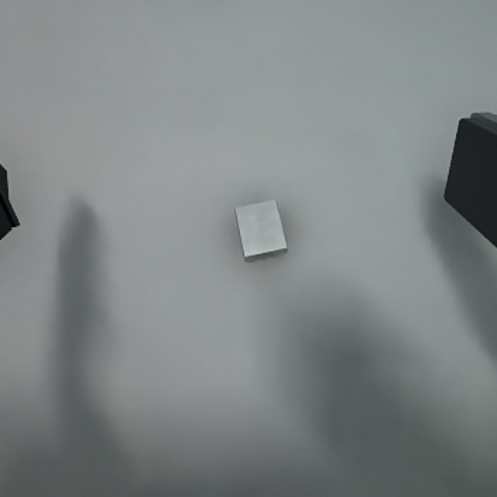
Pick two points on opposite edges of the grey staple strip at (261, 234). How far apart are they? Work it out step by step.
Physical size ~ 1.4 cm
Endpoints: (255, 203), (265, 252)
Apparent size = sqrt((265 - 255)**2 + (252 - 203)**2) = 50 px
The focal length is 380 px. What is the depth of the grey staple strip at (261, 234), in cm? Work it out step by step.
Distance from the camera = focal length * physical size / apparent size = 380 * 1.4 / 50 = 10.6 cm
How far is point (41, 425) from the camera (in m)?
0.091
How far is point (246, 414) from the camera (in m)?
0.092
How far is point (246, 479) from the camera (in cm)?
8.7
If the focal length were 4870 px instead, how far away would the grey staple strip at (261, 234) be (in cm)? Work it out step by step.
Distance from the camera = focal length * physical size / apparent size = 4870 * 1.4 / 50 = 136.4 cm
